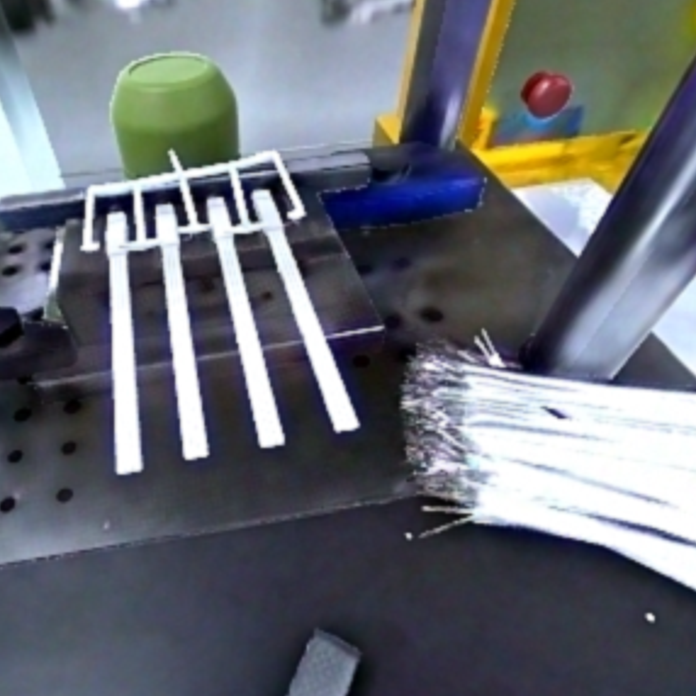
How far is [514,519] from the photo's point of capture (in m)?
0.210

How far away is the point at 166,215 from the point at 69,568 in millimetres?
182

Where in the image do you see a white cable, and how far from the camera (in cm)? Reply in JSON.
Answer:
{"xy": [122, 407], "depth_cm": 17.3}

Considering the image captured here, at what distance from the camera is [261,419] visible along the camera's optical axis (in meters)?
0.177

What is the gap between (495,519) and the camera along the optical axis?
21.1 cm

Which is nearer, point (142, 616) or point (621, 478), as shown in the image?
point (142, 616)

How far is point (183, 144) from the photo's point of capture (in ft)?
2.669

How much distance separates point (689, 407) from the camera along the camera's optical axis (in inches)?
9.45

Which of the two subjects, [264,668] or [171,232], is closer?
[264,668]

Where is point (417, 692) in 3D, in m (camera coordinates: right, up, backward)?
(0.021, -0.117, -0.168)

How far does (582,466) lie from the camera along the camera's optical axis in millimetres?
203

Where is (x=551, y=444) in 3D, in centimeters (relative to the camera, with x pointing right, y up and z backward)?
(7.5, -3.9, -21.3)

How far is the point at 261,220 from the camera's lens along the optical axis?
0.861 feet

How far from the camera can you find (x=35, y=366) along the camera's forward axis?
218mm

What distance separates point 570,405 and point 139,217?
0.223 metres

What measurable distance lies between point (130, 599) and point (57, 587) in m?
0.031

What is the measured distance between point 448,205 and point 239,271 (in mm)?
165
